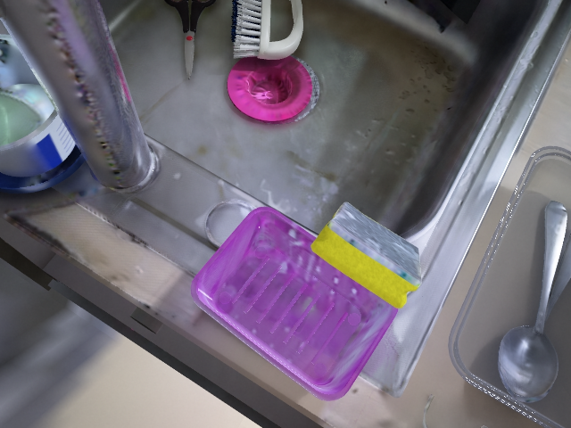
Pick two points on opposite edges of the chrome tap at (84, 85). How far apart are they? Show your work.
True size: about 4.8 cm
Edges: (52, 105), (121, 65)
Size in the image = sqrt((121 - 52)^2 + (105 - 65)^2) = 80 px
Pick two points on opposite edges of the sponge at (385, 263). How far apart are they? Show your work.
True size: about 6.8 cm
Edges: (326, 224), (419, 286)
Size in the image = sqrt((419 - 326)^2 + (286 - 224)^2) = 112 px
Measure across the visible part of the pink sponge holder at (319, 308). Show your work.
True size: about 12.4 cm
Edges: (222, 244), (367, 360)
Size in the image = sqrt((367 - 222)^2 + (360 - 244)^2) = 186 px
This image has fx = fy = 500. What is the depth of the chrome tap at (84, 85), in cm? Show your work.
Distance from the camera = focal length * true size / size in the image = 500 * 4.8 / 80 = 30.0 cm
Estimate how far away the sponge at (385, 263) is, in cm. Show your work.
Distance from the camera = focal length * true size / size in the image = 500 * 6.8 / 112 = 30.4 cm
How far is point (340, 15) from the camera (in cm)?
69.7
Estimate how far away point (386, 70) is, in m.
0.668
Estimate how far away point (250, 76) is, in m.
0.643
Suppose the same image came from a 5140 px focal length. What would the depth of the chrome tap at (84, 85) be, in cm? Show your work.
Distance from the camera = focal length * true size / size in the image = 5140 * 4.8 / 80 = 308.4 cm
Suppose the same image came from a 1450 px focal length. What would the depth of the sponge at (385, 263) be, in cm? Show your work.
Distance from the camera = focal length * true size / size in the image = 1450 * 6.8 / 112 = 88.0 cm
